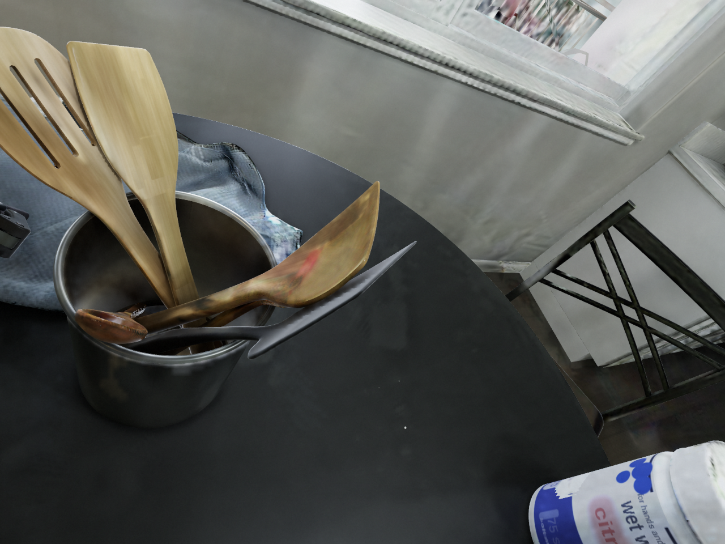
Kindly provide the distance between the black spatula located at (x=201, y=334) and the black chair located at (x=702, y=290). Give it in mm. 1073 mm
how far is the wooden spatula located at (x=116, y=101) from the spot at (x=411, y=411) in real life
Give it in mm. 421 mm
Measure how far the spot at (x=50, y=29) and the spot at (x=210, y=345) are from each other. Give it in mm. 716 mm
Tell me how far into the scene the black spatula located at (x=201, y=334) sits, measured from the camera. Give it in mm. 276 mm
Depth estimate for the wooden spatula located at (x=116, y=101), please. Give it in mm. 260 mm
